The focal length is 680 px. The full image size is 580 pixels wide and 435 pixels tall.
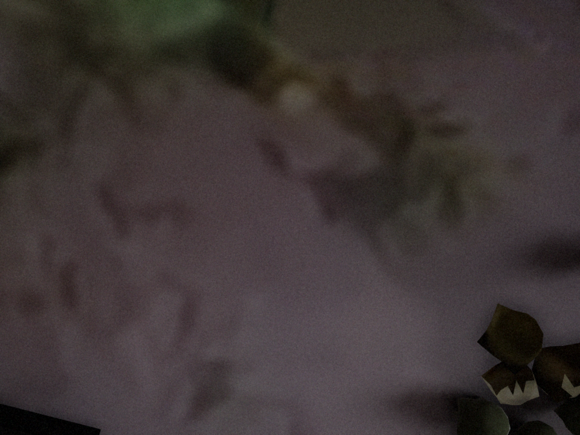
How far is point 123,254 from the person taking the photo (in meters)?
0.175

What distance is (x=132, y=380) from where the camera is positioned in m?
0.192

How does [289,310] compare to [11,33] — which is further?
[289,310]

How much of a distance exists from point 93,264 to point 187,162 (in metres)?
0.038

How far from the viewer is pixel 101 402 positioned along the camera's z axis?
0.195 metres

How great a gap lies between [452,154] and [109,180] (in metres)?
0.083

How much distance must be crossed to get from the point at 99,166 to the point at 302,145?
4.9 centimetres

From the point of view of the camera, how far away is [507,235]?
6.73 inches

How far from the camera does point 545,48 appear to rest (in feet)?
0.497

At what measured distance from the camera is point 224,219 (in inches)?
6.71

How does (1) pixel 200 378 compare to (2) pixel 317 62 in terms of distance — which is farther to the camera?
(1) pixel 200 378

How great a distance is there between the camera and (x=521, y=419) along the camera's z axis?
0.196 meters

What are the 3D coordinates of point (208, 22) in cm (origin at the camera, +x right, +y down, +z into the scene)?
(-1.8, -4.3, 15.0)

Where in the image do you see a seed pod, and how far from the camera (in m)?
(504, 342), 0.170 m

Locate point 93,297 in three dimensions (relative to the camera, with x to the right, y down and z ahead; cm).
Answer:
(-5.2, 2.1, 18.0)

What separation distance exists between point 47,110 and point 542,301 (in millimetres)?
133

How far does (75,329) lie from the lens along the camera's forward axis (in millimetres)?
185
